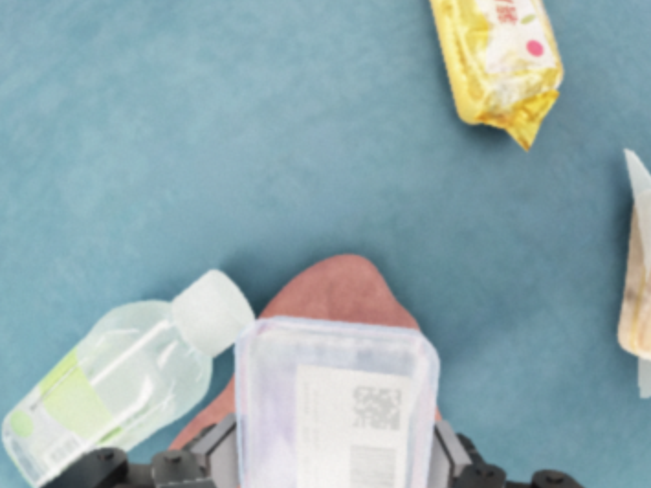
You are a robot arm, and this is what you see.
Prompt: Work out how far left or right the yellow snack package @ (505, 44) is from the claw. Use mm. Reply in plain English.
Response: The sideways correction needed to align the end effector with the yellow snack package @ (505, 44) is 76 millimetres right.

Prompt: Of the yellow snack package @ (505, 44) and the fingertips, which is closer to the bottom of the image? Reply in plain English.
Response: The fingertips are nearer the bottom of the image than the yellow snack package @ (505, 44).

